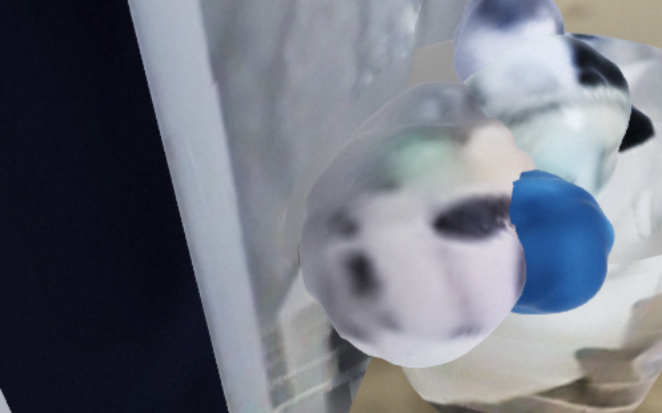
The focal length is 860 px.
Q1. What's the 3D distance pixel column 516, row 111 to pixel column 573, row 257? A rough figure will do.
A1. About 19 centimetres.

Q2. What's the depth to pixel column 550, row 391? A rough figure will do.
A2. About 105 centimetres.

Q3. From this vantage point, how far off is pixel column 516, row 111? A rough figure will do.
A3. About 84 centimetres.

Q4. Which sits in front relative to the camera, pixel column 573, row 257 or pixel column 460, row 407?
A4. Pixel column 573, row 257.

Q5. How far is pixel column 436, row 87 from where the picture was taken? A rough figure will do.
A5. About 89 centimetres.

Q6. Straight-line distance, pixel column 550, row 391 to pixel column 460, row 407? A rough figure will do.
A6. About 14 centimetres.

Q7. Estimate how far from the lens pixel column 594, row 281 is. A rough figure will do.
A7. About 72 centimetres.

Q8. From this vantage point, how far off is pixel column 397, row 324? A rough figure will do.
A8. About 65 centimetres.

